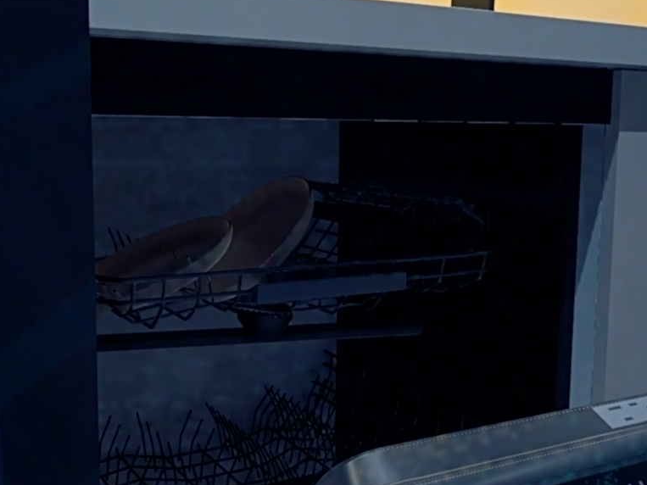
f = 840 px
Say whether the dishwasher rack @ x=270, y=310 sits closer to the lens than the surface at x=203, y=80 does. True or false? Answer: false
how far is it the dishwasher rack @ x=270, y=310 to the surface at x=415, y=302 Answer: 14.3 inches
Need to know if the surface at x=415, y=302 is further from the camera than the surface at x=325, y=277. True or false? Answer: true
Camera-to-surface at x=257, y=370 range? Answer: 53.4 inches
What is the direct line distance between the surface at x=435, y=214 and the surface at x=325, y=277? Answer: 11.2 inches
